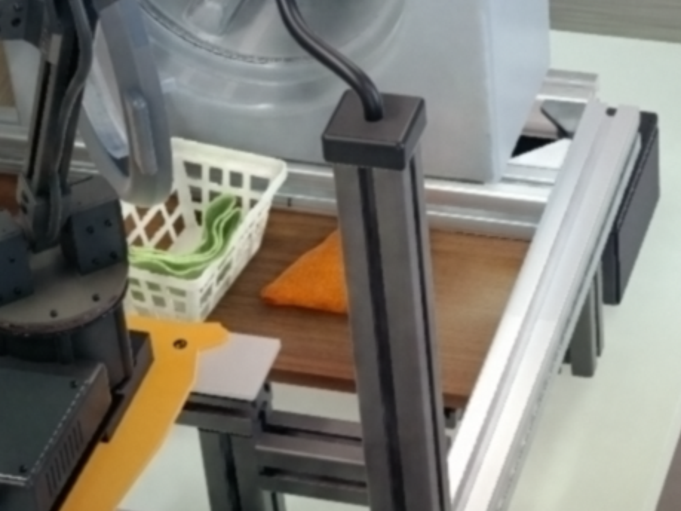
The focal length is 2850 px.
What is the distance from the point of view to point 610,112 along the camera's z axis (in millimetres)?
2166

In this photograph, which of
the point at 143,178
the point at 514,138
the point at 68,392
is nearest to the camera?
the point at 68,392

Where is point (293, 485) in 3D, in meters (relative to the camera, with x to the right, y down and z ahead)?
(-0.031, 0.149, 1.852)

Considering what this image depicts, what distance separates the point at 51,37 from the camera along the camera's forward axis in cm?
150.2

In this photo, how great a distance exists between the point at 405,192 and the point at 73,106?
200mm

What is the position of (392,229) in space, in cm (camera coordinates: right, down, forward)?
(2.8, -1.4, 152.7)

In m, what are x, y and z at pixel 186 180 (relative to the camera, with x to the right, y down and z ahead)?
(-0.112, -0.055, 2.072)

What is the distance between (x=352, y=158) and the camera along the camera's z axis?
1501 millimetres

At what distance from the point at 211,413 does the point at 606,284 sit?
394 millimetres

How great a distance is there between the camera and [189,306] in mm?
1970

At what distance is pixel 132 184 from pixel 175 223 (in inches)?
8.80

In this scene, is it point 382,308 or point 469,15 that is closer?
point 382,308

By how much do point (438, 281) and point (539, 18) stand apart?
0.718 ft

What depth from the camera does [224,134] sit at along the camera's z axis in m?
2.081

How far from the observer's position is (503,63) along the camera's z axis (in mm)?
2001

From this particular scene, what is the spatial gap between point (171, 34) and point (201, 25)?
2.3 centimetres

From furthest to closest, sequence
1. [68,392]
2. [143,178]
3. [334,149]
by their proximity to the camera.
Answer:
[143,178], [68,392], [334,149]

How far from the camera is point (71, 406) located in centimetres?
169.4

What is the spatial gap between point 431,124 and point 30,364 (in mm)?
410

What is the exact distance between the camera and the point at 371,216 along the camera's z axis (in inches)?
60.70

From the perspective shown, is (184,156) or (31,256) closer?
(31,256)

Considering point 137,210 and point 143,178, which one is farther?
point 137,210

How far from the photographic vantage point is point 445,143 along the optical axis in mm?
2022
